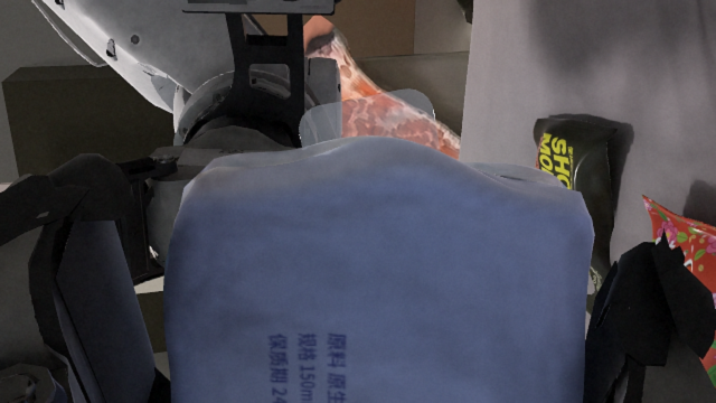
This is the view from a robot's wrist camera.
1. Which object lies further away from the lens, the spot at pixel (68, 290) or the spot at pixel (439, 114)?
spot at pixel (439, 114)
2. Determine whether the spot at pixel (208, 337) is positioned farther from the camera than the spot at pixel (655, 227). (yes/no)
No
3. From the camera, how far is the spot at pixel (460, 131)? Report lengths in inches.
49.1
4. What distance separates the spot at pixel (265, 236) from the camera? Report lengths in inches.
4.1
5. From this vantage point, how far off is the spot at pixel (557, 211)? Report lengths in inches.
4.0
